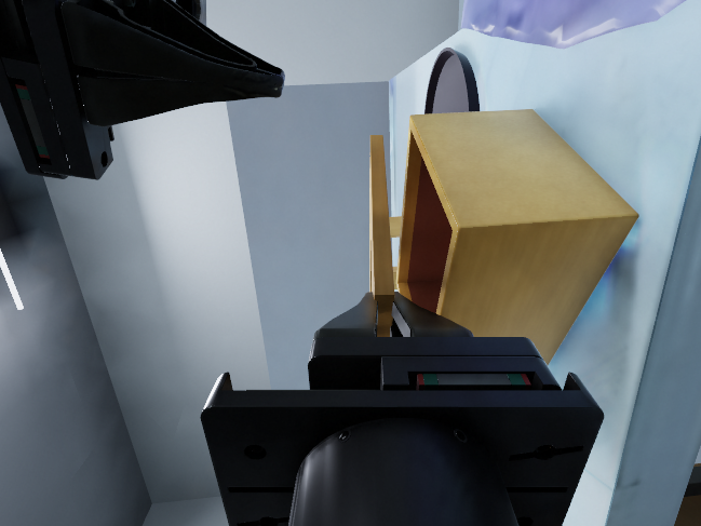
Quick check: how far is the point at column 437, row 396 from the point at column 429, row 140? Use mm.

Roughly 168 millimetres in a straight line.

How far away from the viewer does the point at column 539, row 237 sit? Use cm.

About 17.4 centimetres from the camera.

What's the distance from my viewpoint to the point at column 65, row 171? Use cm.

The camera is 16.9 centimetres from the point at column 65, row 171.

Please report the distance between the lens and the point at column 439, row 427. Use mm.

Estimated at 94 millimetres.

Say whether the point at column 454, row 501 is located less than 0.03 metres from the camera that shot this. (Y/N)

N.

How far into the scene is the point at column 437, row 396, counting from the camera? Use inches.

The depth is 3.8 inches.

